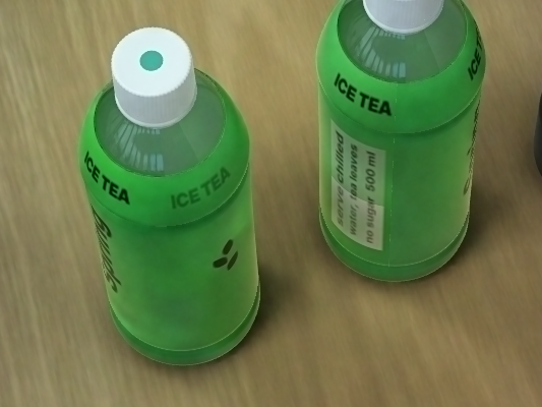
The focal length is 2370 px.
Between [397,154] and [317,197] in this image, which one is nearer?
[397,154]

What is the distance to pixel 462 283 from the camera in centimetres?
104.9

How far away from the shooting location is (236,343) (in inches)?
40.57

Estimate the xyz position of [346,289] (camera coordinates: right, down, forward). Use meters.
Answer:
(0.033, 0.038, 1.050)

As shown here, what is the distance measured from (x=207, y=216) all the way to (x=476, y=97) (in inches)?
4.64

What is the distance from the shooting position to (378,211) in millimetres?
986

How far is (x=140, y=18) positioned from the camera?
43.92 inches

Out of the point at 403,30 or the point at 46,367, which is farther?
the point at 46,367

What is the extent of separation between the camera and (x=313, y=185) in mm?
1073

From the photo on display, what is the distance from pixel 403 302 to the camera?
1046 millimetres

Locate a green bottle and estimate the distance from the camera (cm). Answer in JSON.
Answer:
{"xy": [149, 255], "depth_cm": 93.4}

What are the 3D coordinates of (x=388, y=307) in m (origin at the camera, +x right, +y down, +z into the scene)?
(0.052, 0.046, 1.045)

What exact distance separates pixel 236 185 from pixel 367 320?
0.153 metres

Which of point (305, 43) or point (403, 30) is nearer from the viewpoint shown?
point (403, 30)

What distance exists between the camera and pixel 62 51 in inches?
43.65

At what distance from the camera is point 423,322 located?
41.00 inches

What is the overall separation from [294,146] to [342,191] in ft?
0.319

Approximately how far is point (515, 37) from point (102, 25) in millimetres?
194
